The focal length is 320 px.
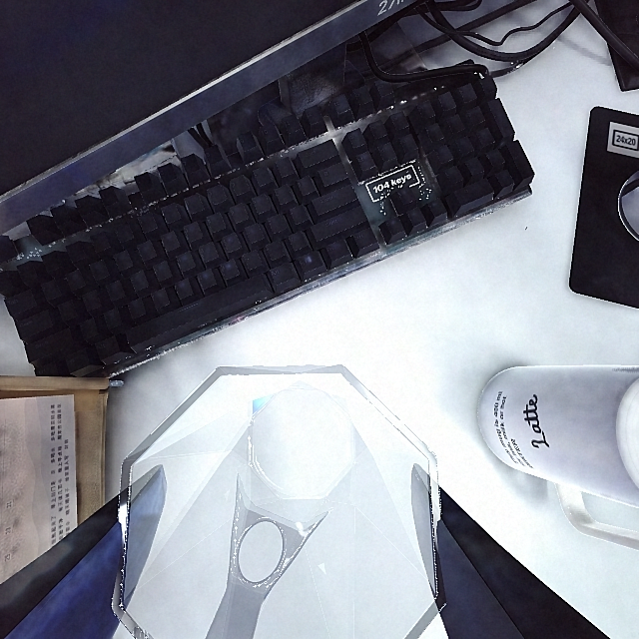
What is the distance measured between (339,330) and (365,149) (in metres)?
0.151

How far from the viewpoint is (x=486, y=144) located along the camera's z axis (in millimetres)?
266

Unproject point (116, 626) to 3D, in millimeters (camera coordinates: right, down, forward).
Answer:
(-48, 72, 76)

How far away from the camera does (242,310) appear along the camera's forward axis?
0.869 feet

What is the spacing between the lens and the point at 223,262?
25.9 centimetres

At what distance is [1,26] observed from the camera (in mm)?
103

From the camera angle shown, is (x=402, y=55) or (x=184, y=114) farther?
(x=402, y=55)

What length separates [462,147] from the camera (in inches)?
10.45

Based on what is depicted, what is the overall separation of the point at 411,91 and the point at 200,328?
270 mm

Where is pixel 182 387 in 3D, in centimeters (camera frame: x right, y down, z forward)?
(-11.5, 5.7, 27.2)

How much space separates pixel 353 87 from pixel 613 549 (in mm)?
436

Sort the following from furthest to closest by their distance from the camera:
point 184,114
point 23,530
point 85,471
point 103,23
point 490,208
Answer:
point 490,208 > point 85,471 > point 23,530 > point 184,114 > point 103,23

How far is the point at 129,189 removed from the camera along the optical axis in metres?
0.289

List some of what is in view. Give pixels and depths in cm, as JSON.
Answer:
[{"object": "white ceramic cup", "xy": [579, 429], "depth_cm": 16.9}, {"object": "black keyboard", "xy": [205, 233], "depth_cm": 25.6}]

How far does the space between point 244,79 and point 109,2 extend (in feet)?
0.207

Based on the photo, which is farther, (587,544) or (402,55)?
(402,55)

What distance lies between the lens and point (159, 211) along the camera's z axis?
26.5 centimetres

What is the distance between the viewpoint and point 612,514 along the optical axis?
25.3 cm
